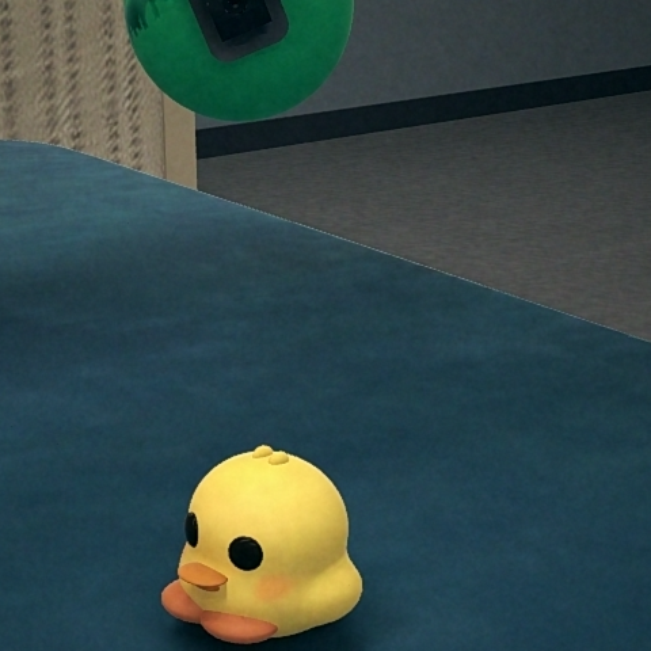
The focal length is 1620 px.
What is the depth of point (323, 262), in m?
0.534
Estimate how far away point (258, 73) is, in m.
0.431
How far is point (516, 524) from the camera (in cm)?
33.6
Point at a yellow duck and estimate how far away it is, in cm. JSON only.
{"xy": [292, 525], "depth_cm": 27.7}
